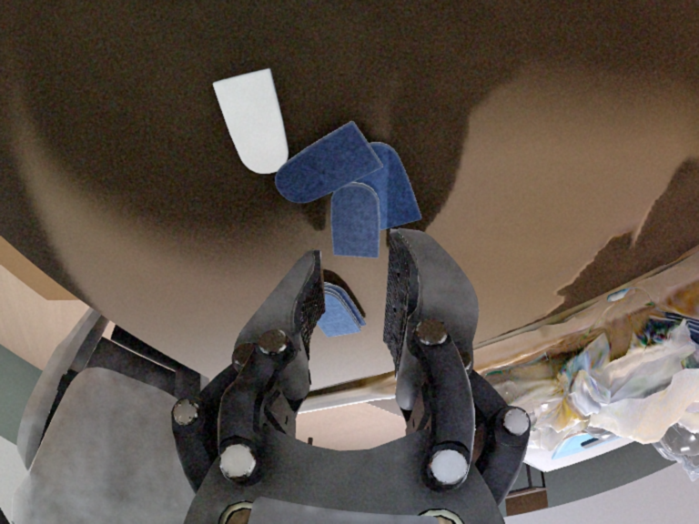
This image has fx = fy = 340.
Is the spot at <601, 95> further away from the camera than the spot at <573, 184>?
Options: No | Yes
No
Which one's further back, the spot at <423, 372> or the spot at <468, 265>?
Options: the spot at <423, 372> | the spot at <468, 265>
the spot at <468, 265>
what is distance of the spot at <450, 52> to the camera
Options: 16 cm | 8 cm
8 cm
Which is the far one, the spot at <177, 430> or the spot at <209, 160>?
Options: the spot at <209, 160> | the spot at <177, 430>
the spot at <209, 160>
Between the spot at <601, 95> and the spot at <468, 265>, what's the distance?
Options: 9 cm | 7 cm
9 cm
If you measured straight from the spot at <209, 160> to the spot at <177, 430> with a ruler, what would you get?
Options: 13 cm | 9 cm
9 cm
